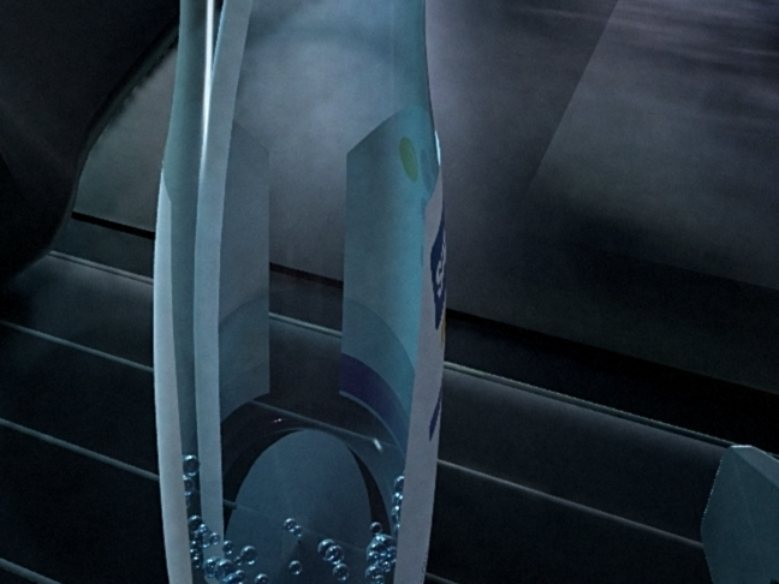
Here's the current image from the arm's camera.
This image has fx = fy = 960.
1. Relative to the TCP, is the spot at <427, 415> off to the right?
yes
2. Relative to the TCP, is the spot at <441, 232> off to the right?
yes
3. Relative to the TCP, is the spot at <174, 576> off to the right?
no
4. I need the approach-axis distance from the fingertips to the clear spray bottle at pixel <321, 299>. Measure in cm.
about 2.4 centimetres
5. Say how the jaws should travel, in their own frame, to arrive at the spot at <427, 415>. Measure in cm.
right: 2.2 centimetres; down: 1.9 centimetres; forward: 3.4 centimetres
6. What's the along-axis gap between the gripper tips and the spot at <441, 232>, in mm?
about 47 millimetres
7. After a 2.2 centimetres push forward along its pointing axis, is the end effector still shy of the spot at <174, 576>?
yes
